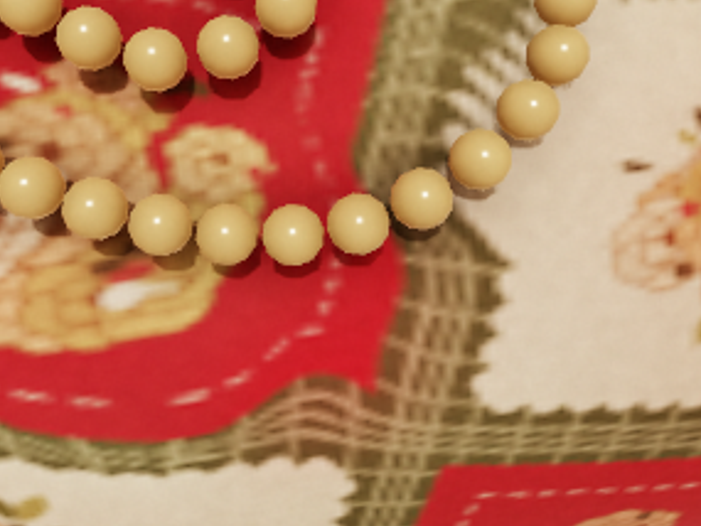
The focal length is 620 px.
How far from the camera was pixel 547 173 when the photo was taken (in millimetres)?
86

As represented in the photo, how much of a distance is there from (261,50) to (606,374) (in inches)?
2.78

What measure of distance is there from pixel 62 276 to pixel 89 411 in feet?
0.070

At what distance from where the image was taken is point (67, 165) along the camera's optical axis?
84 millimetres

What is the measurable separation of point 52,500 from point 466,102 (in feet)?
0.290

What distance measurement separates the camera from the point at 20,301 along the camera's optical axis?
86mm

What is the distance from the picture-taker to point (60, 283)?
8.7 cm

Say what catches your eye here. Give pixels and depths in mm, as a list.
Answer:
- tan bead string (89, 202): 74 mm

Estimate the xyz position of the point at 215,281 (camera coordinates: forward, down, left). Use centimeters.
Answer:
(8.9, 0.2, 2.0)

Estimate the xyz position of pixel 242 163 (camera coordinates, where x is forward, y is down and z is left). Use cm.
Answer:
(8.5, -1.5, 1.6)

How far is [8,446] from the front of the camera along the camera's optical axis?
94 mm

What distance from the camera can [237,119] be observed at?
8.4cm

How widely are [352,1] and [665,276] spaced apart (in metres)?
0.059

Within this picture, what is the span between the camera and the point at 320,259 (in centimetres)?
8.9

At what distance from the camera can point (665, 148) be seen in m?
0.087
